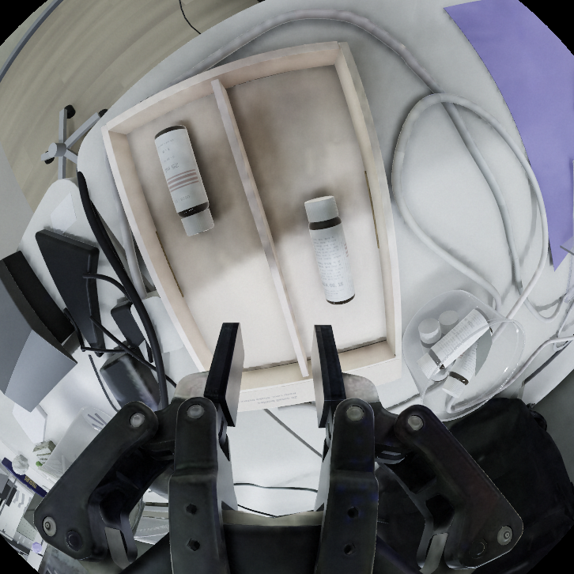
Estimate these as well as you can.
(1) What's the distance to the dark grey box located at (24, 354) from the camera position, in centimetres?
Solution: 18.2 centimeters
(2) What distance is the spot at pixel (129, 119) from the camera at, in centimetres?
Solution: 13.0 centimeters
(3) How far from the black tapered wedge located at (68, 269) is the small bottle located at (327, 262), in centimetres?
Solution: 23.4 centimeters
